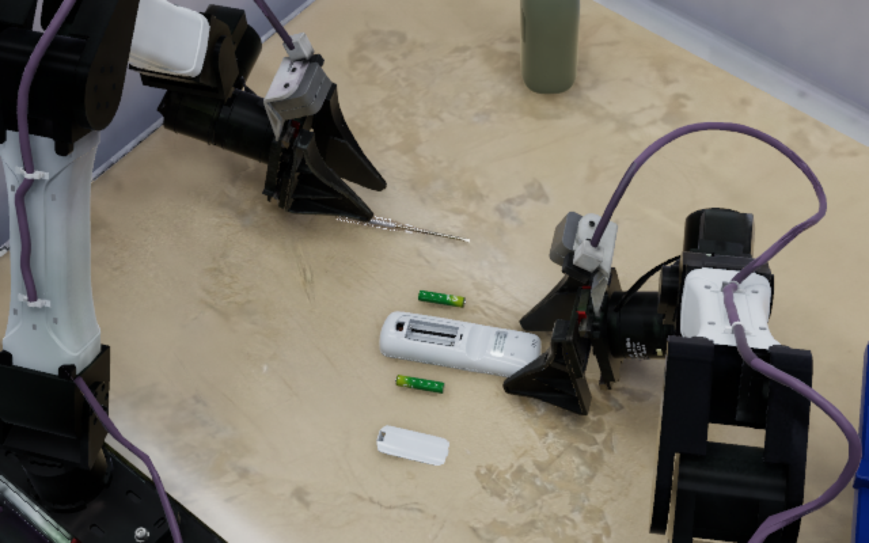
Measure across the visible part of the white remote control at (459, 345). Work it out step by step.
Physical size ≈ 4.4 cm
Opposite edges: (456, 369), (464, 321)
Size in the image = √((464 − 456)² + (369 − 321)²) = 49 px
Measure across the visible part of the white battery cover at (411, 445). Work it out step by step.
Physical size ≈ 6.3 cm
Opposite edges: (377, 437), (447, 454)
Size in the image = √((447 − 377)² + (454 − 437)²) = 72 px
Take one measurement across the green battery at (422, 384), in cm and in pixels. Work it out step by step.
Physical size ≈ 4.4 cm
Opposite edges: (395, 379), (443, 388)
Size in the image = √((443 − 395)² + (388 − 379)²) = 49 px
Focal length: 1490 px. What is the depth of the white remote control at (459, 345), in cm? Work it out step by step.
Depth = focal length × physical size / size in the image = 1490 × 4.4 / 49 = 133.8 cm
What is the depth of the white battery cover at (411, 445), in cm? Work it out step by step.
Depth = focal length × physical size / size in the image = 1490 × 6.3 / 72 = 130.4 cm
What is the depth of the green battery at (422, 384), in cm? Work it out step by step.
Depth = focal length × physical size / size in the image = 1490 × 4.4 / 49 = 133.8 cm
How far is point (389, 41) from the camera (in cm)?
158.4
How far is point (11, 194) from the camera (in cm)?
109.4
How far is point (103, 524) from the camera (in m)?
1.233
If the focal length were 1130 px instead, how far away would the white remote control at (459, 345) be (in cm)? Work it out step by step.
Depth = focal length × physical size / size in the image = 1130 × 4.4 / 49 = 101.5 cm
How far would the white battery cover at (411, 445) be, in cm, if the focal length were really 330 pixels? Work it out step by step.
Depth = focal length × physical size / size in the image = 330 × 6.3 / 72 = 28.9 cm
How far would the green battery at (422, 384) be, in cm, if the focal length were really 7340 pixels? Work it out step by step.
Depth = focal length × physical size / size in the image = 7340 × 4.4 / 49 = 659.1 cm
